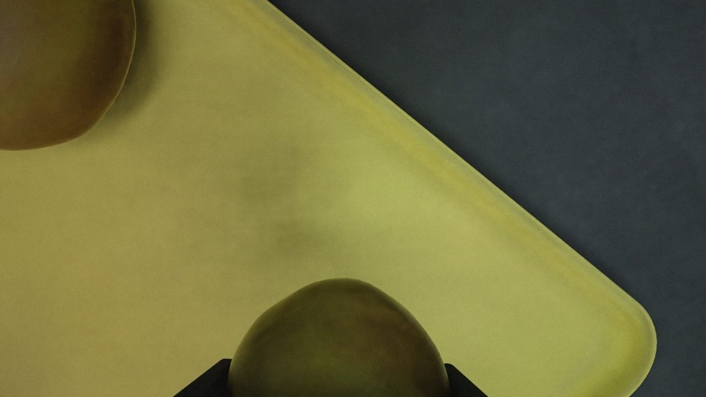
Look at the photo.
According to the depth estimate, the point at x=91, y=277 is 182 mm from the camera.
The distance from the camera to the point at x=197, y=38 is 158 mm.
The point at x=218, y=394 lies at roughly 95 mm from the camera.
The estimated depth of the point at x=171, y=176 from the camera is 172 mm.
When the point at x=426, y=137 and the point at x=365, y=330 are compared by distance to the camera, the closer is the point at x=365, y=330.
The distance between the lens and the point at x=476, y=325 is 199 mm.
